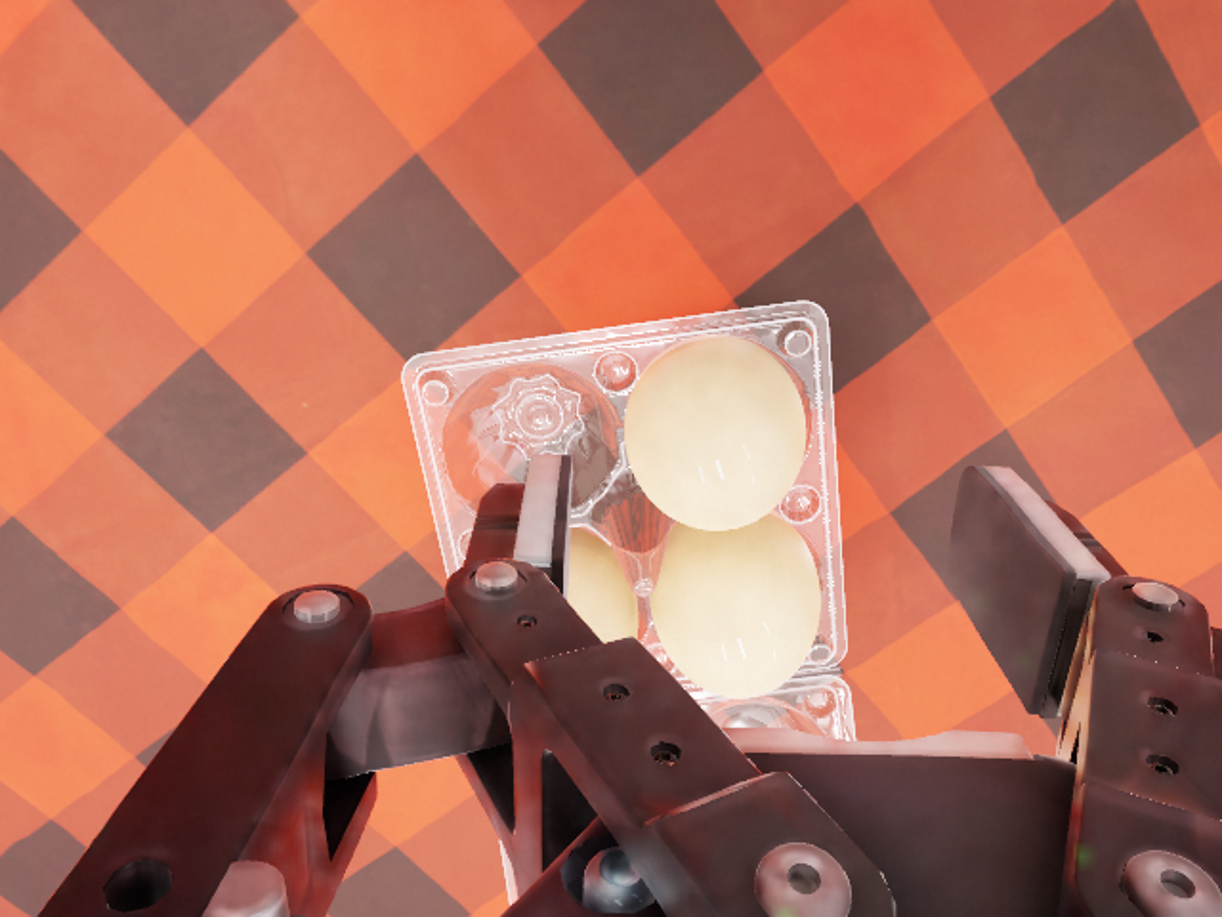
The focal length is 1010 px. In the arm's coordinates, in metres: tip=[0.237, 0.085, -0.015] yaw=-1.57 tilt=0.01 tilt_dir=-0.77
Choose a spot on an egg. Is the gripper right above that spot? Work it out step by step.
Egg: at (718, 463)
Going straight down, the gripper lands at: (714, 383)
Error right in the image ≈ 0.001 m
Error up in the image ≈ -0.013 m
Image right, in the arm's axes = (cos(yaw), sin(yaw)) = (cos(-1.57), sin(-1.57)) = (0.001, -1.000)
Image up, in the arm's axes = (-sin(yaw), cos(yaw)) = (1.000, 0.001)
Move = error right × image right + error up × image up = 0.001 × (0.001, -1.000) + (-0.013) × (1.000, 0.001) = (-0.013, -0.001) m
Target = tip + move = (0.237, 0.085) + (-0.013, -0.001) = (0.224, 0.084) m
Length of the move = √((-0.013)² + (-0.001)²) = 0.013 m
Lined up (within 0.02 m)? 0.013 < 0.02, so yes
